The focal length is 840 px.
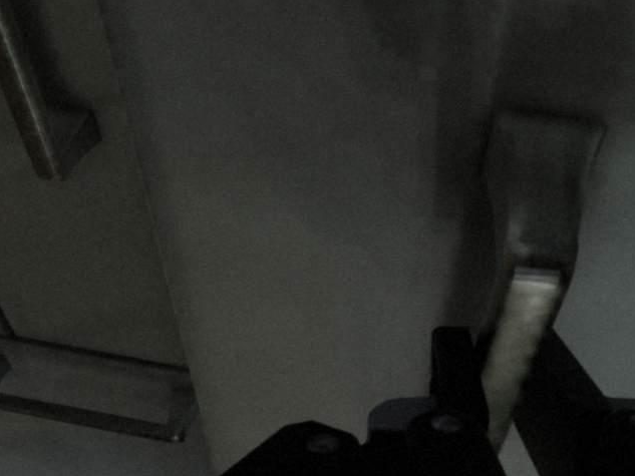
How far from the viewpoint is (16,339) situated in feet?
1.694

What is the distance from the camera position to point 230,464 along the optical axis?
0.299 m

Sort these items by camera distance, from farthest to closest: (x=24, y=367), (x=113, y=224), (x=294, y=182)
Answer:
(x=24, y=367) > (x=113, y=224) > (x=294, y=182)

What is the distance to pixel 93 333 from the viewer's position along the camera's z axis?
48.4 centimetres

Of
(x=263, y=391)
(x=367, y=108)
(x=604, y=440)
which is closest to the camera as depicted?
(x=604, y=440)

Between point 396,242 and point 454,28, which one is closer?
point 454,28

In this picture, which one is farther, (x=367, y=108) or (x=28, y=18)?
(x=28, y=18)

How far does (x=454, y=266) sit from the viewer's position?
18.1 centimetres

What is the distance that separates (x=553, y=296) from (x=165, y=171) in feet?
0.279

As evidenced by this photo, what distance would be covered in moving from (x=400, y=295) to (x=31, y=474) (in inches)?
25.02

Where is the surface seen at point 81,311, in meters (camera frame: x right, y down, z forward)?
(-0.131, 0.041, 0.466)

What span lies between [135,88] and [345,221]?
51mm

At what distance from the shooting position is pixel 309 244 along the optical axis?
186 millimetres

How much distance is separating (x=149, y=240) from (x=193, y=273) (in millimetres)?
198

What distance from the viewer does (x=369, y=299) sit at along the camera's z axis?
0.650ft

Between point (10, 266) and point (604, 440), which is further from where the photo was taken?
point (10, 266)

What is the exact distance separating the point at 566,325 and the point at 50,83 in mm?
224

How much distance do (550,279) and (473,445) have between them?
29mm

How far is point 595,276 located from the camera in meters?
0.174

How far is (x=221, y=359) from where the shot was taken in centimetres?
23.7

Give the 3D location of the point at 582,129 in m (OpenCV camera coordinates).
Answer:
(0.045, -0.018, 0.141)

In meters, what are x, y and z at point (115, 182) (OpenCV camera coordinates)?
(-0.088, -0.024, 0.367)

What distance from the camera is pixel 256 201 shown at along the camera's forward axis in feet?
0.583
